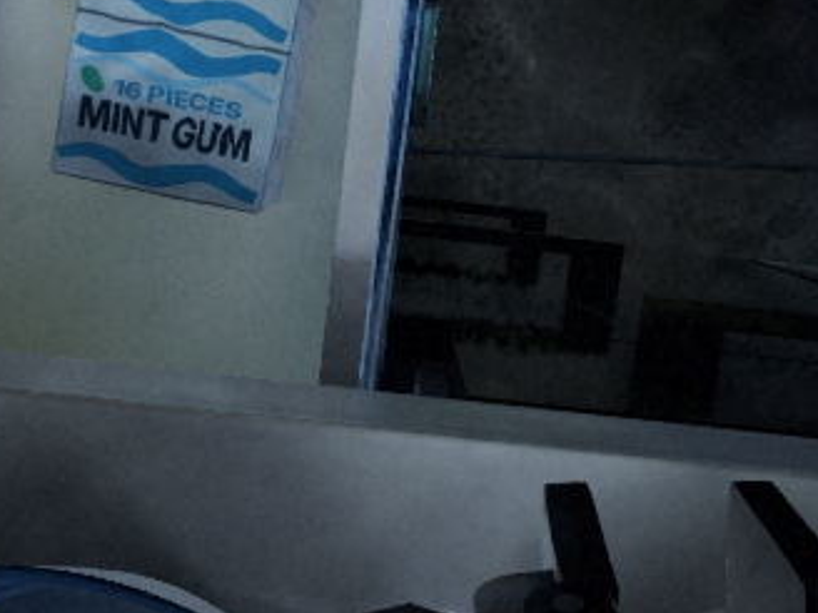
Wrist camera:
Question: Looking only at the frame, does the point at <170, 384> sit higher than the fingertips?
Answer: Yes.

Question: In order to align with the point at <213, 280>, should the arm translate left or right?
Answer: Left.

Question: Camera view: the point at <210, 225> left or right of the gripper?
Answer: Left.

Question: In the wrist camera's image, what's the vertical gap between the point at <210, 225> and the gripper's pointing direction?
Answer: Up by 1.8 cm.

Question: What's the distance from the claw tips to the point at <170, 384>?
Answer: 15.7 cm.

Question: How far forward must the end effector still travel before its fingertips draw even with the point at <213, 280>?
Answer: 23.9 cm.

